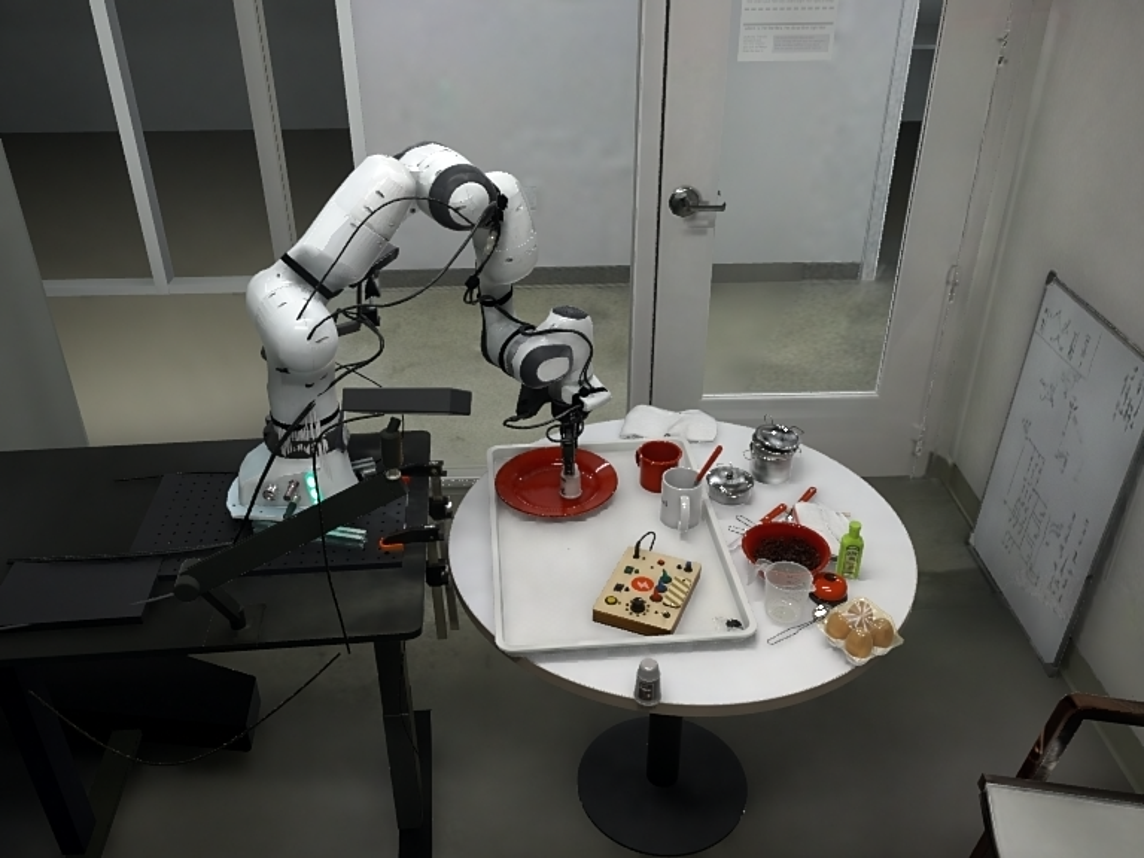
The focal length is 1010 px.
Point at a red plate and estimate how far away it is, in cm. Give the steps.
Pixel: (531, 481)
Edge pixels: (494, 481), (618, 481)
Span in pixels = 618 - 494 = 124 px
Real span ≈ 25.8 cm
Depth = focal length × real span / span in pixels = 1010 × 25.8 / 124 = 210.1 cm
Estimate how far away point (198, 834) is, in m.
2.263
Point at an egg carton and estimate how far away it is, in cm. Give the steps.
Pixel: (860, 639)
Edge pixels: (840, 603), (878, 655)
Span in pixels = √((878 - 840)² + (655 - 603)²) = 64 px
Real span ≈ 10.3 cm
Depth = focal length × real span / span in pixels = 1010 × 10.3 / 64 = 162.5 cm
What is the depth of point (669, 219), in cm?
295.7
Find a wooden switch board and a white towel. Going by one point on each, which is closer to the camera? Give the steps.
Wooden switch board: at (651, 593), depth ≈ 179.7 cm
White towel: at (647, 419), depth ≈ 234.6 cm
Depths: 179.7 < 234.6
Closer: wooden switch board
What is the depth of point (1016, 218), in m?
2.913
